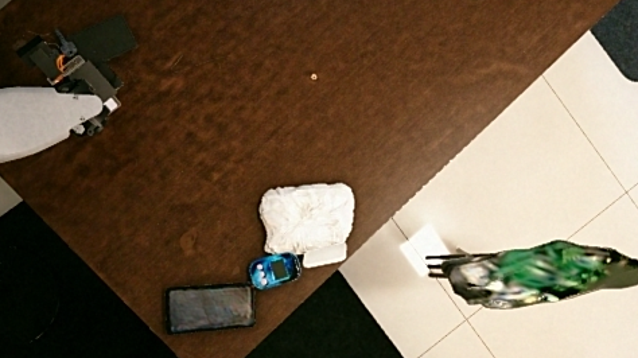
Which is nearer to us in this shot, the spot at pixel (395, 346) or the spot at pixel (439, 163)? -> The spot at pixel (439, 163)
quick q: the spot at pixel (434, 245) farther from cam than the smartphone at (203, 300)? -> Yes
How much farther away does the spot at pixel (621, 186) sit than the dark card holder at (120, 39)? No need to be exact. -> 0.8 m
